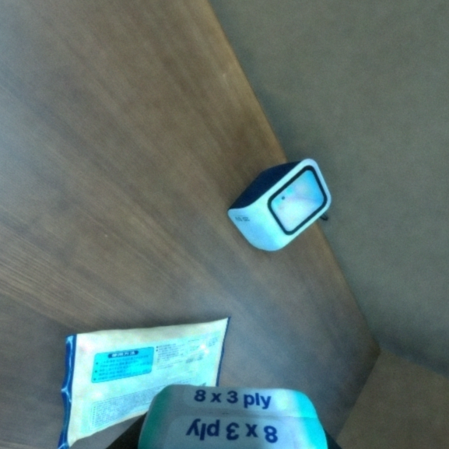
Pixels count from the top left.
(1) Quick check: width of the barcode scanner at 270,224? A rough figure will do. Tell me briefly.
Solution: It measures about 14 cm.
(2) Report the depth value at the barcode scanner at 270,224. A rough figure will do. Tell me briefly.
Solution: I'd say 34 cm.
